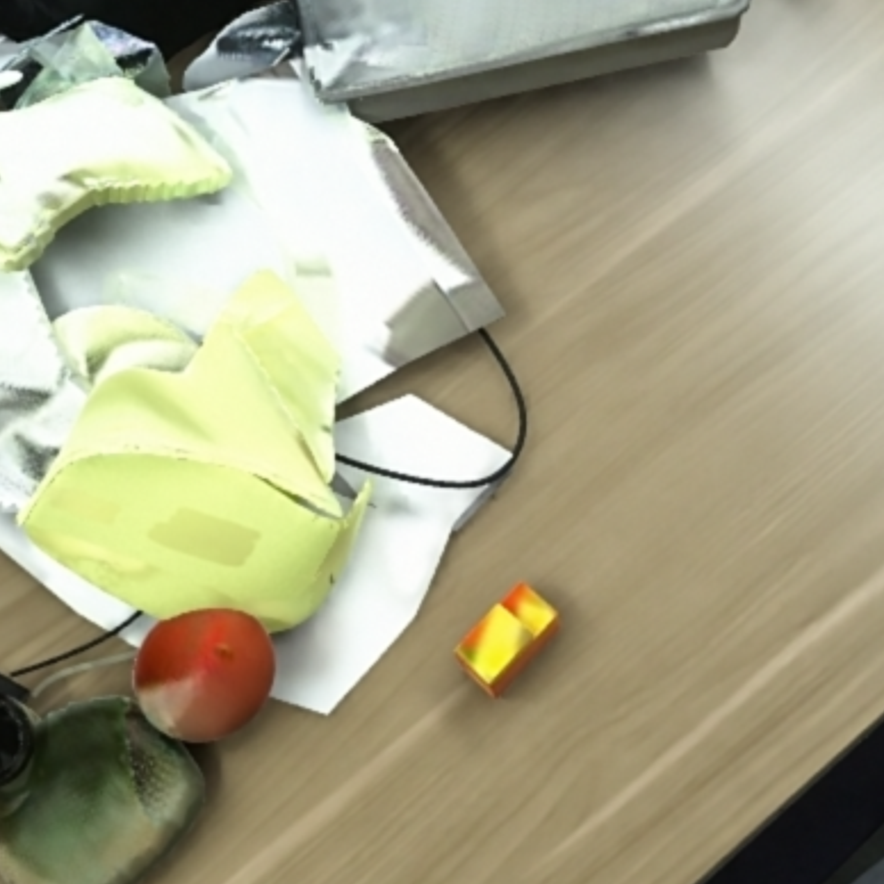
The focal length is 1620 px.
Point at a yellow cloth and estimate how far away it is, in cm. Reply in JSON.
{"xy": [254, 431], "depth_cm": 96.5}
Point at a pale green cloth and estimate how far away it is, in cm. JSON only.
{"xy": [92, 137], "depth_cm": 104.8}
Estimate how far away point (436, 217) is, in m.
1.07
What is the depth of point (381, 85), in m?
1.07
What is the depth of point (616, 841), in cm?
92.9
